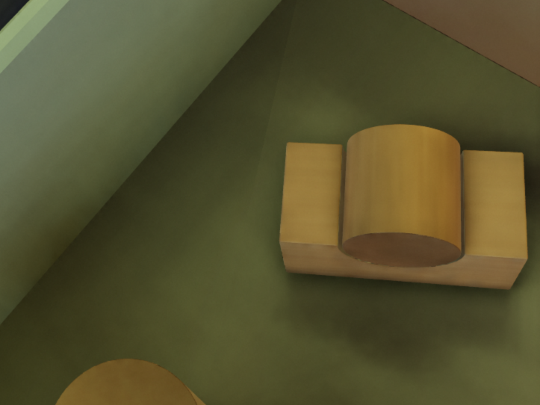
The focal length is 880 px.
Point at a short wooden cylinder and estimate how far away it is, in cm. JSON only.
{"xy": [399, 226], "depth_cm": 20.9}
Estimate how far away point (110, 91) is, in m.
0.238
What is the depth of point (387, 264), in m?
0.233
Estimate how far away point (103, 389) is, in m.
0.160
